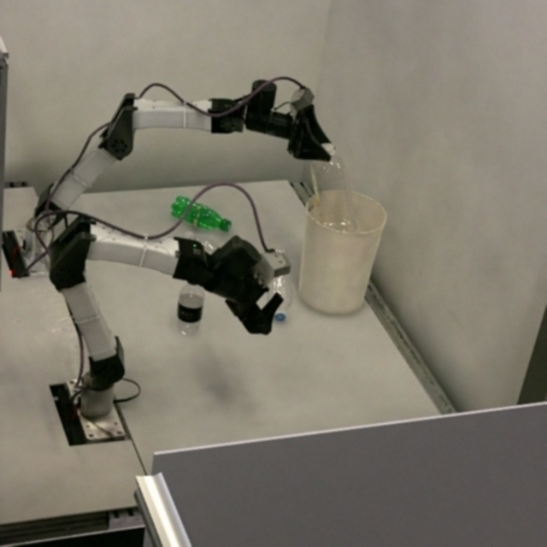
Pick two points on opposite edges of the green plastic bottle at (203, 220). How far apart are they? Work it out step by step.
Real span ≈ 5.8 cm
Edges: (200, 228), (209, 208)
Apparent span = √((209 - 200)² + (228 - 208)²) = 22 px
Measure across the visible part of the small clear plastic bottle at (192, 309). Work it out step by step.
Real span ≈ 5.9 cm
Edges: (177, 307), (202, 311)
Apparent span = √((202 - 177)² + (311 - 307)²) = 25 px
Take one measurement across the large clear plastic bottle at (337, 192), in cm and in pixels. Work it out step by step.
Real span ≈ 8.5 cm
Edges: (315, 196), (351, 190)
Apparent span = √((351 - 315)² + (196 - 190)²) = 36 px
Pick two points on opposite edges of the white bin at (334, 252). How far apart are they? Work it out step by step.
Real span ≈ 17.5 cm
Edges: (302, 249), (376, 256)
Apparent span = √((376 - 302)² + (256 - 249)²) = 74 px
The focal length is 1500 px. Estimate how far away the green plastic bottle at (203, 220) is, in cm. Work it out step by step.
Depth = focal length × real span / apparent span = 1500 × 5.8 / 22 = 395.5 cm
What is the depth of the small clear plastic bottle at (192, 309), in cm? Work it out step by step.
Depth = focal length × real span / apparent span = 1500 × 5.9 / 25 = 354.0 cm
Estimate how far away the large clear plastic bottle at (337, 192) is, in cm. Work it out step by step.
Depth = focal length × real span / apparent span = 1500 × 8.5 / 36 = 354.2 cm
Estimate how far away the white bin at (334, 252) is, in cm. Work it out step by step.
Depth = focal length × real span / apparent span = 1500 × 17.5 / 74 = 354.7 cm
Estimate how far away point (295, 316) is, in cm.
357.6
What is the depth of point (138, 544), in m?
2.971
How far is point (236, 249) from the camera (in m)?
2.977
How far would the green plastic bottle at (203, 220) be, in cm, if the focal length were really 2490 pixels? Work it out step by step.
Depth = focal length × real span / apparent span = 2490 × 5.8 / 22 = 656.5 cm
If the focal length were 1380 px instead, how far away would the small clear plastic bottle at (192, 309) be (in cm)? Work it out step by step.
Depth = focal length × real span / apparent span = 1380 × 5.9 / 25 = 325.7 cm
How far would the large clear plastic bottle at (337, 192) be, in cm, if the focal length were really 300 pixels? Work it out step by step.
Depth = focal length × real span / apparent span = 300 × 8.5 / 36 = 70.8 cm
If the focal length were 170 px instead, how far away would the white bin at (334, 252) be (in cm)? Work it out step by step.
Depth = focal length × real span / apparent span = 170 × 17.5 / 74 = 40.2 cm
